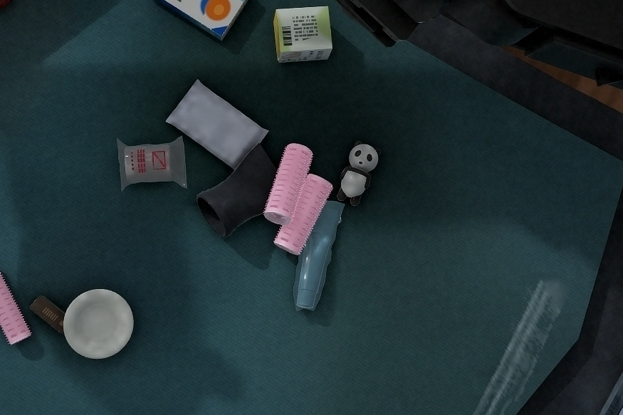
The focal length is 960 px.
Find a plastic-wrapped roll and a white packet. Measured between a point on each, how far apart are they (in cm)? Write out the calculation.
Plastic-wrapped roll: pixel (154, 161), depth ≈ 92.4 cm
White packet: pixel (228, 127), depth ≈ 95.7 cm
Gap across the image ≈ 7.5 cm
Depth gap = 95.7 − 92.4 = 3.3 cm
Straight-line distance = √(gap across the image² + depth gap²) = √(7.5² + 3.3²) = 8.2 cm
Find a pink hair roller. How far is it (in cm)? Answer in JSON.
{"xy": [11, 322], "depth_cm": 90.9}
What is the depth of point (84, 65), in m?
0.956
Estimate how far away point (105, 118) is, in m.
0.956
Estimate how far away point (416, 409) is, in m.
0.975
